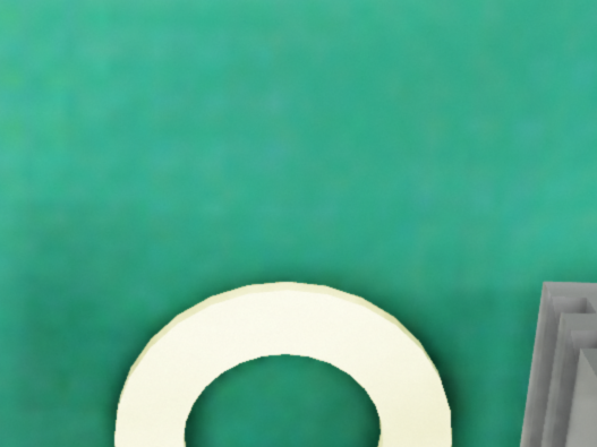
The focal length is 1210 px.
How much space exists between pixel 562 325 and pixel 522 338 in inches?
0.70

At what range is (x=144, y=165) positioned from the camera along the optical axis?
3.09 inches

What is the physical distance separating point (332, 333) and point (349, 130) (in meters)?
0.014

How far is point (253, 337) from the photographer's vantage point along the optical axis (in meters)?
0.082

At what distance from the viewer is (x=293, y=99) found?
0.077 metres

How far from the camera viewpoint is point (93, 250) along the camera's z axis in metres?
0.081

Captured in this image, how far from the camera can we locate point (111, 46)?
0.247 feet

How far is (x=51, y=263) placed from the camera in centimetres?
8.1

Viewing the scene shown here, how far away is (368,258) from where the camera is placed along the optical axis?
8.2 centimetres

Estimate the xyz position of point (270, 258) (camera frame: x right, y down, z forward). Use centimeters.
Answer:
(-0.2, 0.2, 8.2)

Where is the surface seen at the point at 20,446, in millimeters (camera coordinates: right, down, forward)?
(-20, 16, 86)

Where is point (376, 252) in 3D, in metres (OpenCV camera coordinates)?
(0.005, 0.002, 0.082)

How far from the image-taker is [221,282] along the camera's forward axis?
82 millimetres

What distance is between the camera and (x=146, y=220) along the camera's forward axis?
3.15 inches

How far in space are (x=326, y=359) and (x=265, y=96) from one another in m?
0.019
